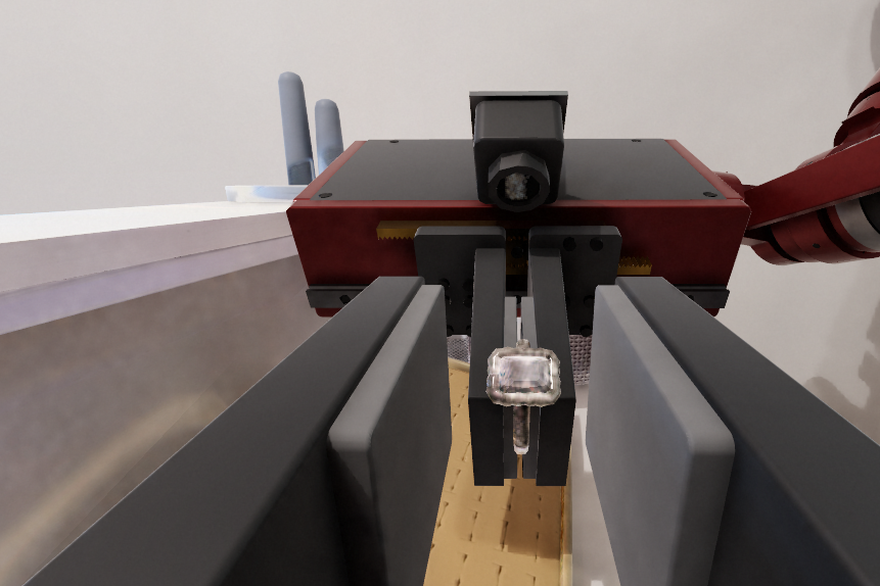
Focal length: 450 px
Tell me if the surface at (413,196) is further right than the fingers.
no
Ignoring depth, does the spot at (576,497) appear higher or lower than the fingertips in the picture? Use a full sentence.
The spot at (576,497) is lower in the picture.
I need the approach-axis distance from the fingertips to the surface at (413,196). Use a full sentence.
Counting only the direction the gripper points, the surface at (413,196) is ahead of the jaw tips by 3.7 in.
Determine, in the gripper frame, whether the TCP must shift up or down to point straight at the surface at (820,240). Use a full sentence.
For pointing at the surface at (820,240), the required vertical shift in the end effector's frame is down.
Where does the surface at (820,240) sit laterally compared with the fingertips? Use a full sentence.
Seen from the wrist camera, the surface at (820,240) is offset from the fingertips by 9.0 in to the right.
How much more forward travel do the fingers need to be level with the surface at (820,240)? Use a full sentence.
The remaining forward travel before the fingers are even with the surface at (820,240) is 10.9 in.
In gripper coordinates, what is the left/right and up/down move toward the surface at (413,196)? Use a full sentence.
To center the surface at (413,196) on the tool axis, the gripper moves 1.3 in to the left and 0.6 in up.
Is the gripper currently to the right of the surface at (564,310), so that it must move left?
no
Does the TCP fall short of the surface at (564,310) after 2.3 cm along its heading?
yes
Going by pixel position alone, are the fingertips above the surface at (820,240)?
No.
